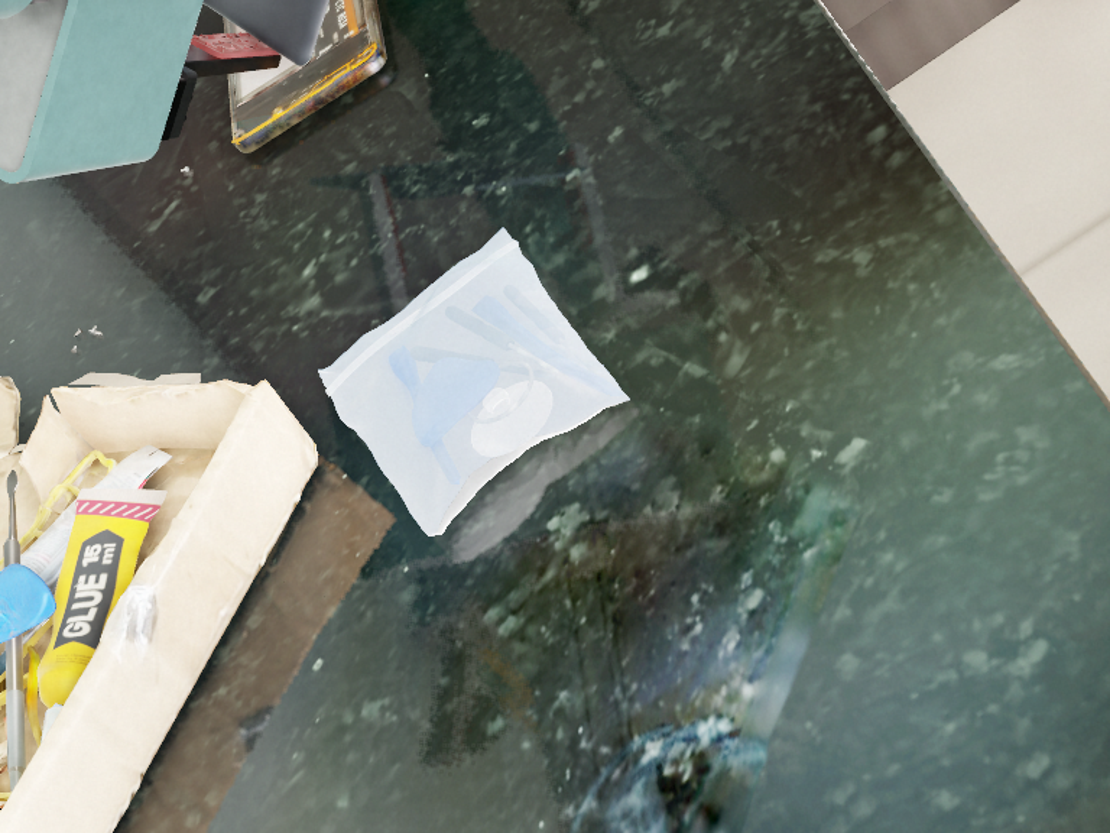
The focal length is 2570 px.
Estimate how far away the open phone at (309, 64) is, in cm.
104.5
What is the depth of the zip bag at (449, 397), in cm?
82.4
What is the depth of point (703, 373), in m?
0.77
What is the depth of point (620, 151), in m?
0.87
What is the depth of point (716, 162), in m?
0.83
